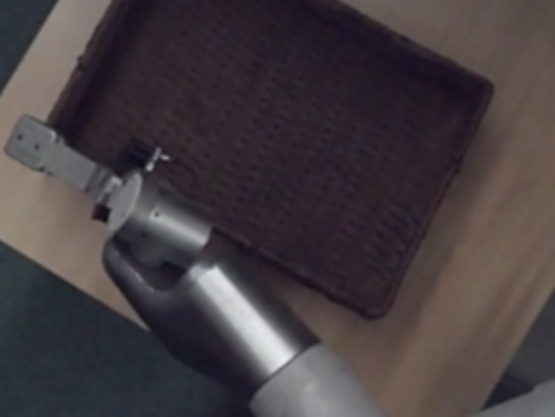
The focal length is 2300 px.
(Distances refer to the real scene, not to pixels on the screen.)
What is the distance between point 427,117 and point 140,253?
0.472 metres

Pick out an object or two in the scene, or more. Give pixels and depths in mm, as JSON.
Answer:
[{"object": "brown wicker basket", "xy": [288, 90], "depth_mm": 2406}]

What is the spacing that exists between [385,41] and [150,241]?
42.3cm

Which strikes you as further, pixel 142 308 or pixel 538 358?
pixel 538 358

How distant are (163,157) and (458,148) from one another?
1.003 feet

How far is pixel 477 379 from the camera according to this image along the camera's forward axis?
238.6 centimetres

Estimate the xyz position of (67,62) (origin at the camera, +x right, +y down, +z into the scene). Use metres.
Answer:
(-0.220, -0.154, 2.412)

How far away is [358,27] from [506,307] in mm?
329

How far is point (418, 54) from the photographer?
2295 millimetres

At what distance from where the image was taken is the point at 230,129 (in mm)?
2402

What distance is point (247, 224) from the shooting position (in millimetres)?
2389

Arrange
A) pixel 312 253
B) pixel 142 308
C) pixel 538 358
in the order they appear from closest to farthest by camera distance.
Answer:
pixel 142 308, pixel 312 253, pixel 538 358

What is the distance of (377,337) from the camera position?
2.389 m

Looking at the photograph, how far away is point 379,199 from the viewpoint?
239.8 cm

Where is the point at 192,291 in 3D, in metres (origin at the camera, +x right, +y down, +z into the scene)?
(-0.074, 0.072, 1.990)

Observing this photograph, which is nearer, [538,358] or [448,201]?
[448,201]

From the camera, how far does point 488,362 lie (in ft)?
7.835

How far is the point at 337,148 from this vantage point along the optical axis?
2400 millimetres
